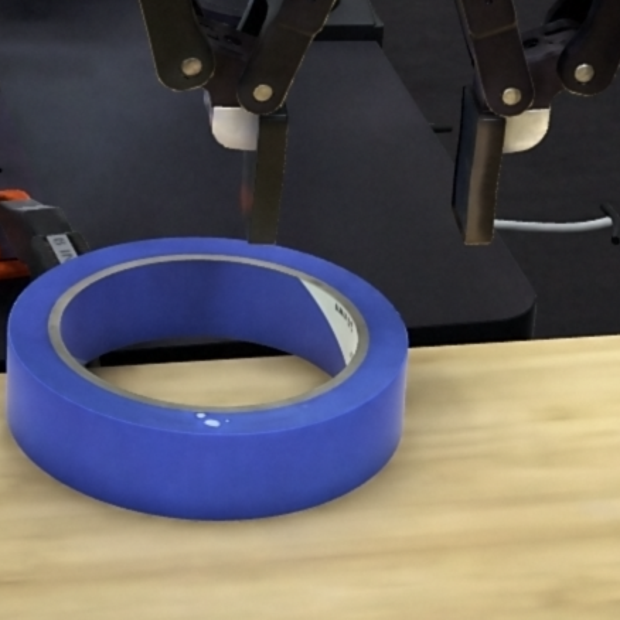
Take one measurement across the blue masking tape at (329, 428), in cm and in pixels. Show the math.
Actual size ≈ 10.0 cm
Edges: (7, 379), (406, 379)
Apparent size = 406 - 7 = 399 px
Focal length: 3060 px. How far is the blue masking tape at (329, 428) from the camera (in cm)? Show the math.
Distance from the camera = focal length · actual size / apparent size = 3060 · 10.0 / 399 = 76.7 cm
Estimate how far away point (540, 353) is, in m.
0.833
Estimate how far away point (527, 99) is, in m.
0.759
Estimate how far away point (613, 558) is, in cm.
74.4
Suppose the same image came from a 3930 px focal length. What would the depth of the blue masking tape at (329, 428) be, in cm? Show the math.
Distance from the camera = focal length · actual size / apparent size = 3930 · 10.0 / 399 = 98.5 cm
